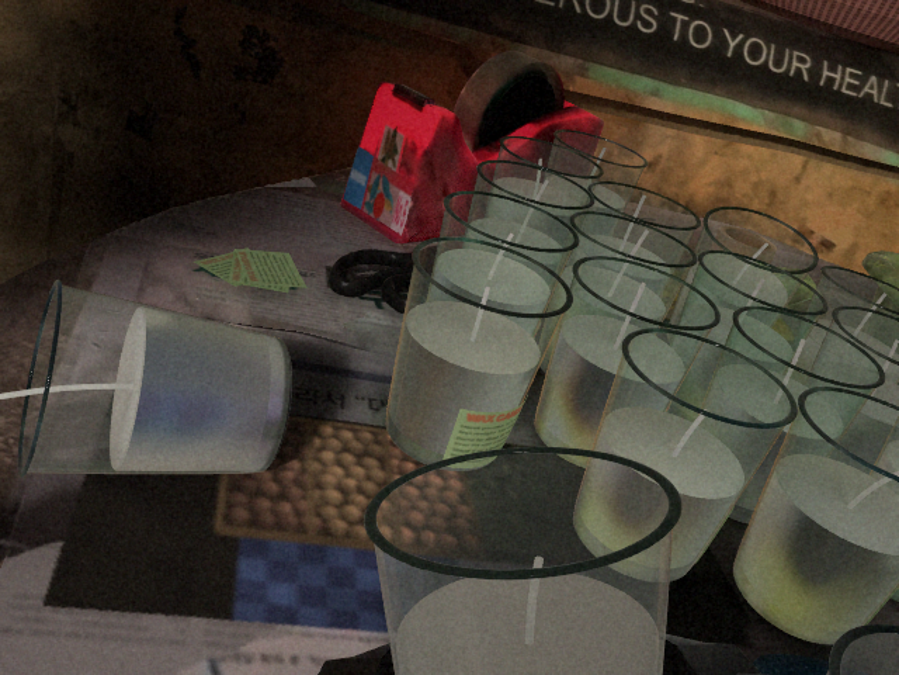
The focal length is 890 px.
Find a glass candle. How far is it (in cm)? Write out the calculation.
Pixel: (447, 378)
Edge pixels: (399, 343), (539, 366)
Span in the image = sqrt((539 - 399)**2 + (366 - 343)**2) = 142 px
Physical span ~ 5.9 cm
Distance = focal length * physical span / span in the image = 890 * 5.9 / 142 = 37.0 cm
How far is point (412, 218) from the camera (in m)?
0.592
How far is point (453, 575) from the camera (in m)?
0.168
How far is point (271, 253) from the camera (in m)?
0.513
